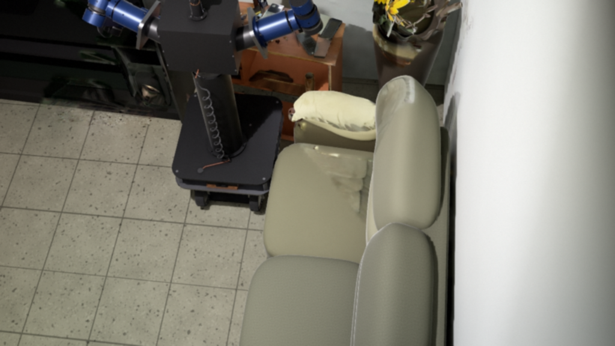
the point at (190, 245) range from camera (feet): 12.3
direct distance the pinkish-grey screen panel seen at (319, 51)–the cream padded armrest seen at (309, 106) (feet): 0.8
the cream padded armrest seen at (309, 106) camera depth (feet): 11.3
